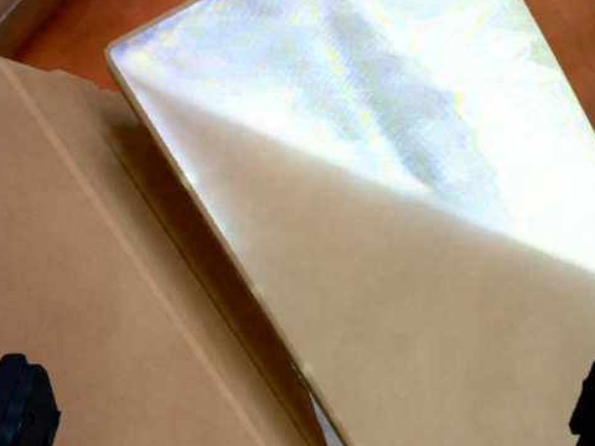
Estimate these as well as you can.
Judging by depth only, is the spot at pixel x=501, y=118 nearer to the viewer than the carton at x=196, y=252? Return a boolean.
True
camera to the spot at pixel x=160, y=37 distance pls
18.6 cm.
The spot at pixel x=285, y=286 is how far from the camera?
19.8 cm.
